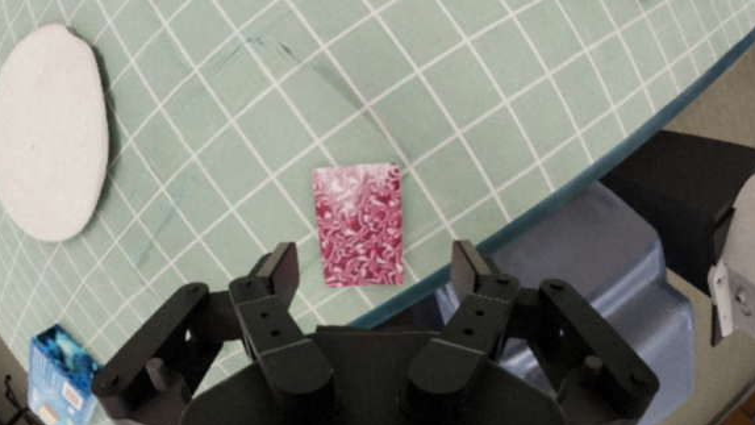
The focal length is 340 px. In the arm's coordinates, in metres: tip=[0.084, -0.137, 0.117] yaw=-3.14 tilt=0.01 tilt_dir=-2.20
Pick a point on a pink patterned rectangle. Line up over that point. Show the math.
Pink patterned rectangle: at (374, 237)
Spot straight below the gripper: (374, 214)
Error right in the image ≈ 0.000 m
Error up in the image ≈ -0.016 m
Image right, in the arm's axes = (cos(yaw), sin(yaw)) = (cos(-3.14), sin(-3.14)) = (-1.000, -0.002)
Image up, in the arm's axes = (-sin(yaw), cos(yaw)) = (0.002, -1.000)
Move = error right × image right + error up × image up = 0.000 × (-1.000, -0.002) + (-0.016) × (0.002, -1.000) = (0.000, 0.016) m
New position = tip + move = (0.084, -0.137) + (0.000, 0.016) = (0.084, -0.121) m
Distance to move = √(0.000² + 0.016²) = 0.016 m
Already lined up (within 0.02 m)? 0.016 < 0.02, so yes
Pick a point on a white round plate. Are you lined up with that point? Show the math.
White round plate: at (42, 107)
Spot straight below the gripper: (374, 214)
Error right in the image ≈ -0.297 m
Error up in the image ≈ 0.108 m
Image right, in the arm's axes = (cos(yaw), sin(yaw)) = (cos(-3.14), sin(-3.14)) = (-1.000, -0.002)
Image up, in the arm's axes = (-sin(yaw), cos(yaw)) = (0.002, -1.000)
Move = error right × image right + error up × image up = -0.297 × (-1.000, -0.002) + 0.108 × (0.002, -1.000) = (0.297, -0.107) m
New position = tip + move = (0.084, -0.137) + (0.297, -0.107) = (0.381, -0.244) m
Distance to move = √(0.297² + (-0.107)²) = 0.316 m
Lined up (within 0.02 m)? 0.316 ≥ 0.02, so no
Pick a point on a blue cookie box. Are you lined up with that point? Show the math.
Blue cookie box: at (62, 407)
Spot straight below the gripper: (374, 214)
Error right in the image ≈ -0.382 m
Error up in the image ≈ -0.220 m
Image right, in the arm's axes = (cos(yaw), sin(yaw)) = (cos(-3.14), sin(-3.14)) = (-1.000, -0.002)
Image up, in the arm's axes = (-sin(yaw), cos(yaw)) = (0.002, -1.000)
Move = error right × image right + error up × image up = -0.382 × (-1.000, -0.002) + (-0.220) × (0.002, -1.000) = (0.382, 0.221) m
New position = tip + move = (0.084, -0.137) + (0.382, 0.221) = (0.466, 0.084) m
Distance to move = √(0.382² + 0.221²) = 0.441 m
Lined up (within 0.02 m)? 0.441 ≥ 0.02, so no
